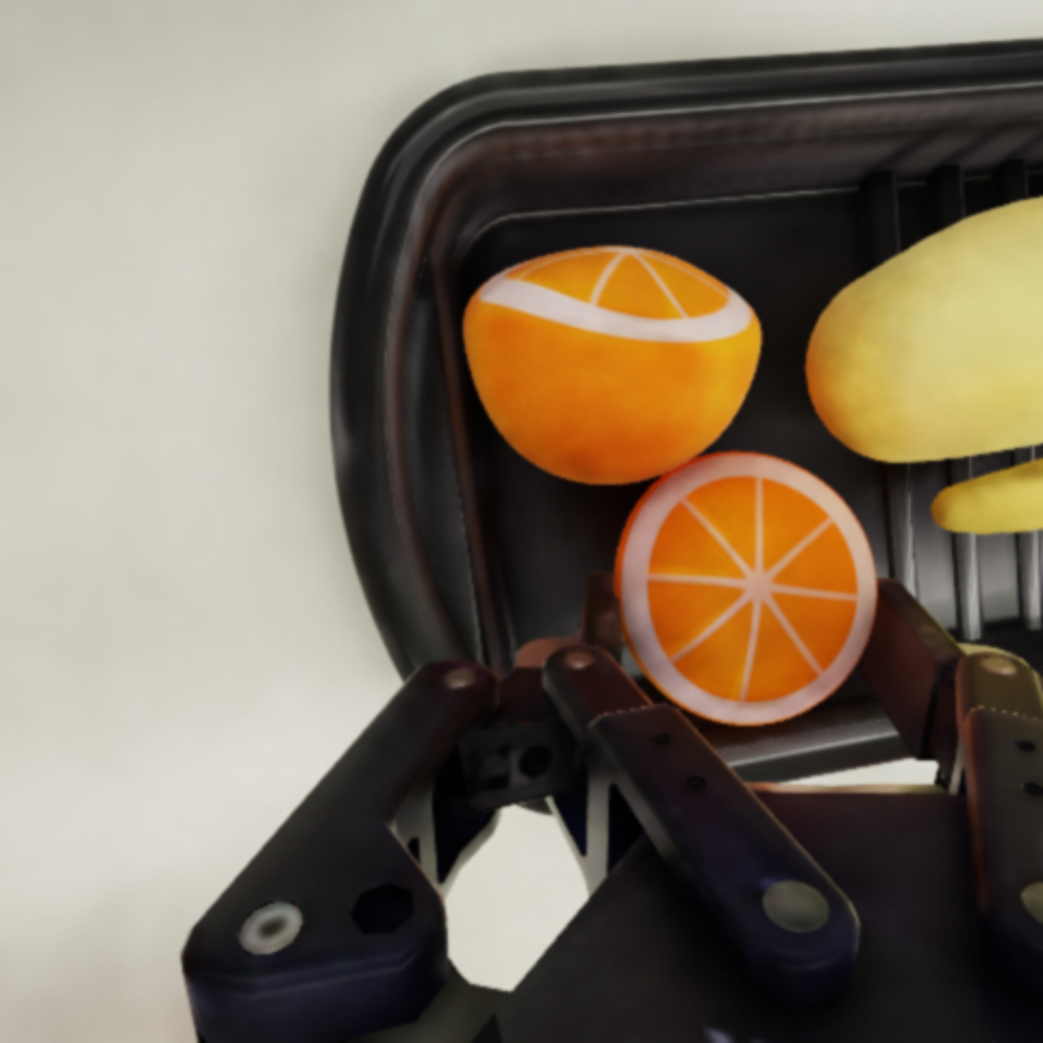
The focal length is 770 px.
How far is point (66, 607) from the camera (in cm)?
17.4
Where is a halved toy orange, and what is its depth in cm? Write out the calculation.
Location: (720, 605)
Opposite edges: (721, 452), (770, 723)
Span in the image = sqrt((770 - 721)**2 + (723 - 452)**2) = 275 px
Real span ~ 5.4 cm
Distance from the camera = focal length * real span / span in the image = 770 * 5.4 / 275 = 15.1 cm
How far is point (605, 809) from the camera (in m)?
0.100
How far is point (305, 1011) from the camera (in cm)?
6.9
